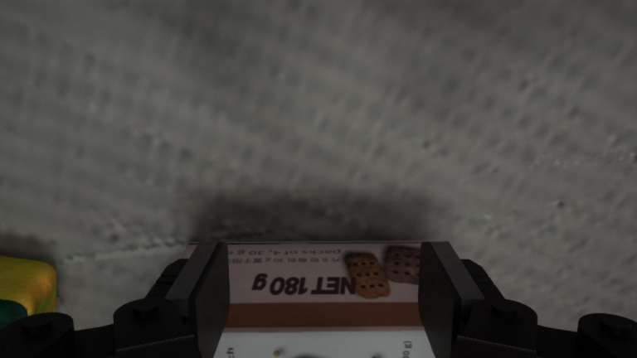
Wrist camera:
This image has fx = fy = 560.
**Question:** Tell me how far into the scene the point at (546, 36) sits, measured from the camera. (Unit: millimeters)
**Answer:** around 187 mm

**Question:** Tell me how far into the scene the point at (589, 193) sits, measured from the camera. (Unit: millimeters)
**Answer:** around 214 mm

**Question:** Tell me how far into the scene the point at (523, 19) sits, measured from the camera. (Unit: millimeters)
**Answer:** around 184 mm

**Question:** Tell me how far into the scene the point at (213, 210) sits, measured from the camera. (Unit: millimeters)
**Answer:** around 216 mm

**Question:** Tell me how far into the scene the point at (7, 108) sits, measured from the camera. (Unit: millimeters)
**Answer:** around 196 mm

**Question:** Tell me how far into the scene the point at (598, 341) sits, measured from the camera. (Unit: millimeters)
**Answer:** around 98 mm

